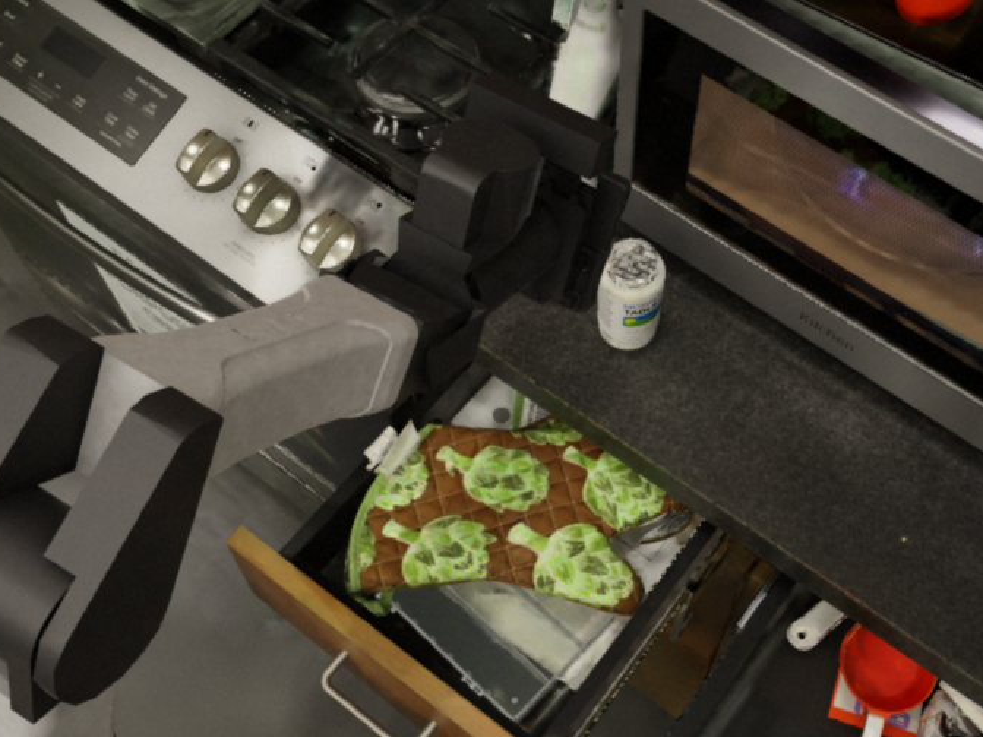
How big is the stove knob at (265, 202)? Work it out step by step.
Real size ≈ 5.2 cm
Edges: (245, 182), (291, 228)
Size in the image = sqrt((291 - 245)^2 + (228 - 182)^2) = 65 px
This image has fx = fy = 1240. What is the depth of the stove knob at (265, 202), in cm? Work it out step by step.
Depth = focal length * real size / size in the image = 1240 * 5.2 / 65 = 99.2 cm
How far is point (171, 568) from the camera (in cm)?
49.9
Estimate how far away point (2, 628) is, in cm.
46.1
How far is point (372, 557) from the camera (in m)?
1.028
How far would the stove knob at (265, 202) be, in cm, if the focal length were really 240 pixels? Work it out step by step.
Depth = focal length * real size / size in the image = 240 * 5.2 / 65 = 19.2 cm
